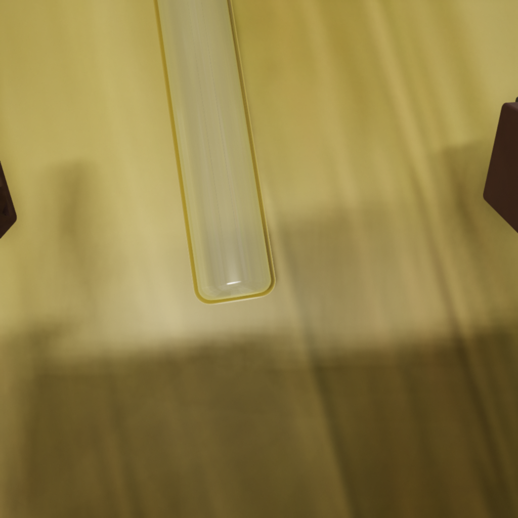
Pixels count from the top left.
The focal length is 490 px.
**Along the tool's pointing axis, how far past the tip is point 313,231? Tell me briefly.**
Close to 2.1 cm.

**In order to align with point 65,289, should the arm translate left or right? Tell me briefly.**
Pretty sure it's left.

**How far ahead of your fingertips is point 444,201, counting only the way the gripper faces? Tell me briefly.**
2.4 cm.

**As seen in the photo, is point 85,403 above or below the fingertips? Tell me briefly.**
Point 85,403 appears below the fingertips in the photo.

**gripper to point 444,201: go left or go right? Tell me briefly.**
Right for point 444,201.

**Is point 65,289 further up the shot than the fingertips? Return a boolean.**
False.

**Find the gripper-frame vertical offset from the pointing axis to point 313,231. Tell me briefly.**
Shift 2.6 cm down.

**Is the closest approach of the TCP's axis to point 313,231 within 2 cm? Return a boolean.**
False

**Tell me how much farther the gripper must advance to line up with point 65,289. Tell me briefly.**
1.4 cm along the approach axis.

